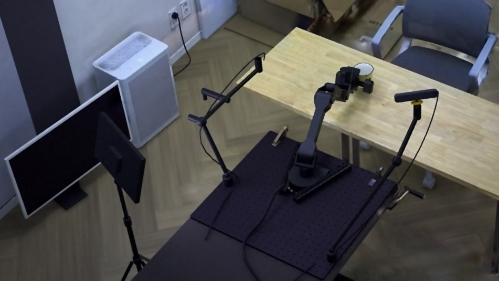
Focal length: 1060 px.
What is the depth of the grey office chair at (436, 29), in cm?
570.2
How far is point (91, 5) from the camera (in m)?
5.571
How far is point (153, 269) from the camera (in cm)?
420.8
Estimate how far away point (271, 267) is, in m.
4.189
